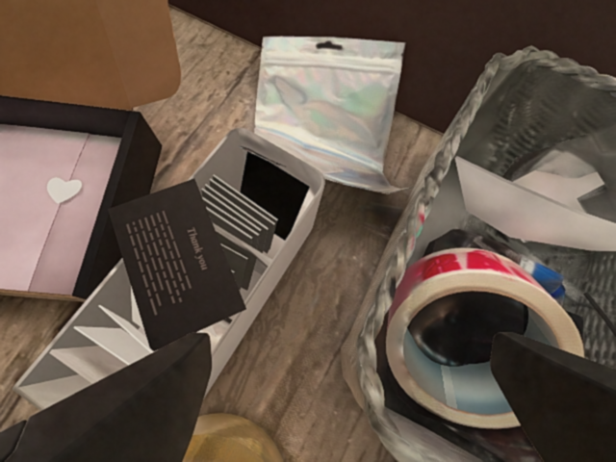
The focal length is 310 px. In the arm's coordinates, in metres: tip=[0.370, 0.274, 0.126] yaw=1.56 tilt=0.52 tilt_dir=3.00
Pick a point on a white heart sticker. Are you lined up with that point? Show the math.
White heart sticker: pixel (61, 192)
Going straight down, the gripper lands at: (302, 337)
Error right in the picture ≈ -0.211 m
Error up in the picture ≈ 0.119 m
Picture right, in the arm's axes = (cos(yaw), sin(yaw)) = (cos(1.56), sin(1.56)) = (0.011, 1.000)
Picture up, in the arm's axes = (-sin(yaw), cos(yaw)) = (-1.000, 0.011)
Move = error right × picture right + error up × picture up = -0.211 × (0.011, 1.000) + 0.119 × (-1.000, 0.011) = (-0.121, -0.210) m
Target = tip + move = (0.370, 0.274) + (-0.121, -0.210) = (0.249, 0.064) m
Length of the move = √((-0.121)² + (-0.210)²) = 0.242 m
Lined up (within 0.02 m)? 0.242 ≥ 0.02, so no
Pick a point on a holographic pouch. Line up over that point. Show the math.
Holographic pouch: pixel (322, 93)
Going straight down, the gripper lands at: (302, 337)
Error right in the picture ≈ 0.017 m
Error up in the picture ≈ 0.230 m
Picture right, in the arm's axes = (cos(yaw), sin(yaw)) = (cos(1.56), sin(1.56)) = (0.011, 1.000)
Picture up, in the arm's axes = (-sin(yaw), cos(yaw)) = (-1.000, 0.011)
Move = error right × picture right + error up × picture up = 0.017 × (0.011, 1.000) + 0.230 × (-1.000, 0.011) = (-0.230, 0.020) m
Target = tip + move = (0.370, 0.274) + (-0.230, 0.020) = (0.140, 0.294) m
Length of the move = √((-0.230)² + 0.020²) = 0.231 m
Lined up already (within 0.02 m)? 0.231 ≥ 0.02, so no
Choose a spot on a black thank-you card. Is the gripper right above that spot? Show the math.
Black thank-you card: pixel (165, 230)
Going straight down, the gripper lands at: (302, 337)
Error right in the picture ≈ -0.090 m
Error up in the picture ≈ 0.062 m
Picture right, in the arm's axes = (cos(yaw), sin(yaw)) = (cos(1.56), sin(1.56)) = (0.011, 1.000)
Picture up, in the arm's axes = (-sin(yaw), cos(yaw)) = (-1.000, 0.011)
Move = error right × picture right + error up × picture up = -0.090 × (0.011, 1.000) + 0.062 × (-1.000, 0.011) = (-0.063, -0.089) m
Target = tip + move = (0.370, 0.274) + (-0.063, -0.089) = (0.307, 0.185) m
Length of the move = √((-0.063)² + (-0.089)²) = 0.109 m
Lined up (within 0.02 m)? 0.109 ≥ 0.02, so no
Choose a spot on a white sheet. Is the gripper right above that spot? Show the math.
White sheet: pixel (534, 208)
Going straight down, the gripper lands at: (302, 337)
Error right in the picture ≈ 0.116 m
Error up in the picture ≈ 0.068 m
Picture right, in the arm's axes = (cos(yaw), sin(yaw)) = (cos(1.56), sin(1.56)) = (0.011, 1.000)
Picture up, in the arm's axes = (-sin(yaw), cos(yaw)) = (-1.000, 0.011)
Move = error right × picture right + error up × picture up = 0.116 × (0.011, 1.000) + 0.068 × (-1.000, 0.011) = (-0.067, 0.117) m
Target = tip + move = (0.370, 0.274) + (-0.067, 0.117) = (0.303, 0.391) m
Length of the move = √((-0.067)² + 0.117²) = 0.135 m
Lined up (within 0.02 m)? 0.135 ≥ 0.02, so no
